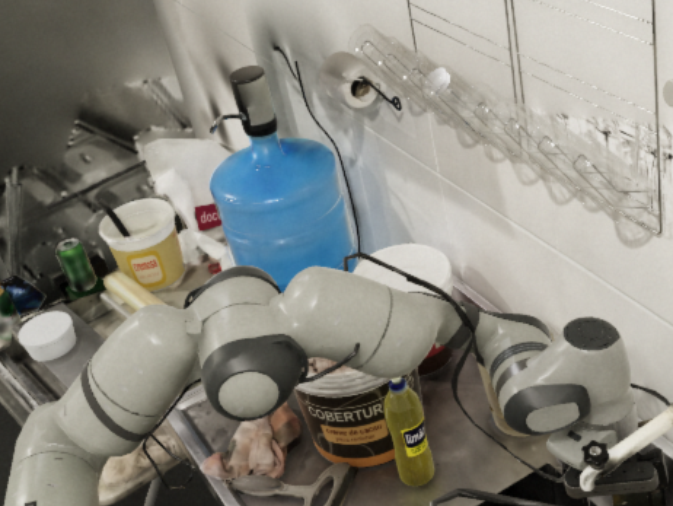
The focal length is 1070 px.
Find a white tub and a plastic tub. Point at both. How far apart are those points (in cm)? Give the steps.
White tub: pixel (53, 328), depth ≈ 224.7 cm
Plastic tub: pixel (153, 241), depth ≈ 246.0 cm
Offset in the image plane ≈ 25.4 cm
Depth offset = 246.0 - 224.7 = 21.3 cm
Straight-line distance = √(offset in the image plane² + depth offset²) = √(25.4² + 21.3²) = 33.1 cm
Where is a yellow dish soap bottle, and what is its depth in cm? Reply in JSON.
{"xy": [407, 427], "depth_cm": 166.9}
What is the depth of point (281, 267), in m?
2.17
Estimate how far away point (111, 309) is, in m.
2.51
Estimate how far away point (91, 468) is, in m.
1.36
